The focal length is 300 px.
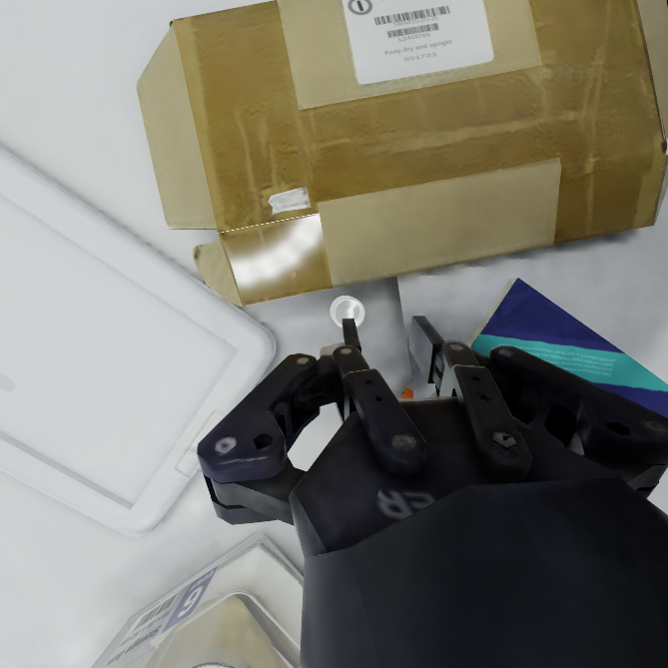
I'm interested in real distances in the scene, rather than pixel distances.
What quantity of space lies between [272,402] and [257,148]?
0.465 ft

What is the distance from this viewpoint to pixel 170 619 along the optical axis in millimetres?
213

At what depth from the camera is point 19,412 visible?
0.751 feet

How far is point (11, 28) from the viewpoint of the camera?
20.2 cm

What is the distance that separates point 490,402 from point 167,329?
0.22m

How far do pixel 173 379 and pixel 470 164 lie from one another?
0.25 m

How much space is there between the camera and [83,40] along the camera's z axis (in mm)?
205

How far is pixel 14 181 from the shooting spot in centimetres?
20.4

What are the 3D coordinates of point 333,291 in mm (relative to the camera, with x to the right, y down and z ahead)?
(-1, -33, 233)

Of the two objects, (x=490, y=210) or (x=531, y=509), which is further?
(x=490, y=210)

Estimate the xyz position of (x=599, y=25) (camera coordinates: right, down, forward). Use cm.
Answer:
(14.5, -16.8, 16.4)

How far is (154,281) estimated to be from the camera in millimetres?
216

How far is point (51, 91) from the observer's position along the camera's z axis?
0.21 meters

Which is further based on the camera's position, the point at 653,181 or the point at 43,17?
the point at 43,17

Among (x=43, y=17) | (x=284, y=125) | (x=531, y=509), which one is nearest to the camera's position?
(x=531, y=509)

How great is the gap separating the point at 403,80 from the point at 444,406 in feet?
0.57

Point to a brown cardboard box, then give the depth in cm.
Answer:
[307,188], 16.4 cm

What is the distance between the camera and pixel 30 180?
0.20 metres
